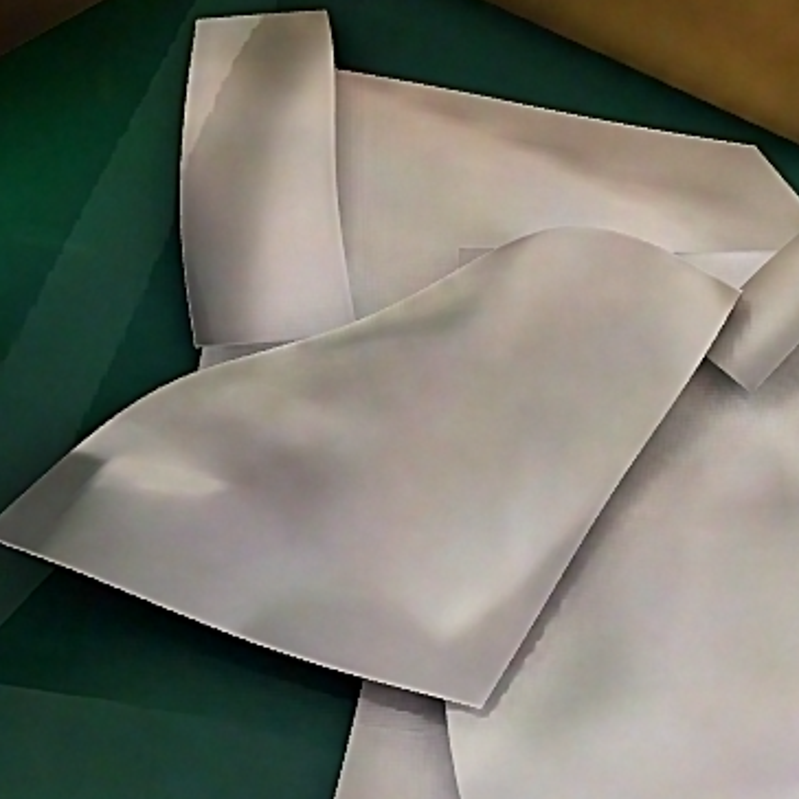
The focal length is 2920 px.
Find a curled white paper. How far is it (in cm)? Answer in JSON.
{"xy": [273, 257], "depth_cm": 69.2}
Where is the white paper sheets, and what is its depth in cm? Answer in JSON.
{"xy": [433, 519], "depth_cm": 60.4}
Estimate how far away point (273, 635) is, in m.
0.587
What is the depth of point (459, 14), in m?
0.778
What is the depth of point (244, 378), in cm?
63.9
